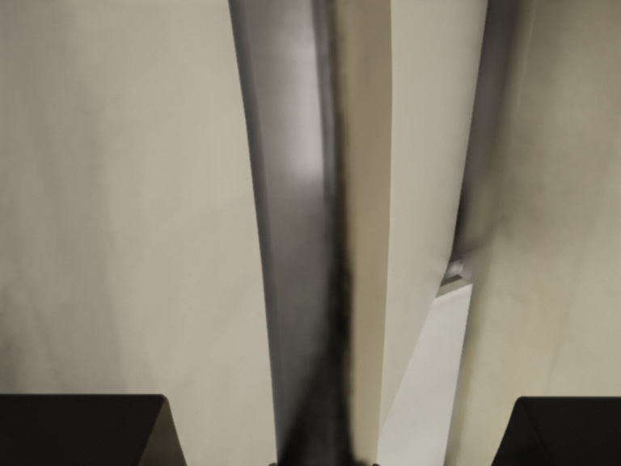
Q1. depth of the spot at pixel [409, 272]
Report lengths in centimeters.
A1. 53.0cm

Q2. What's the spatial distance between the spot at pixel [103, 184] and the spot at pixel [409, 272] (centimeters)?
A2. 42.4cm

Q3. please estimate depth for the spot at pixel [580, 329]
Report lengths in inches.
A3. 31.8in

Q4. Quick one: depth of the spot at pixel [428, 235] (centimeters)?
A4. 59.2cm

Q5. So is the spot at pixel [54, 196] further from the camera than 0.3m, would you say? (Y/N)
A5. N

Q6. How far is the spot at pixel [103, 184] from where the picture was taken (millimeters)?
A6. 130mm

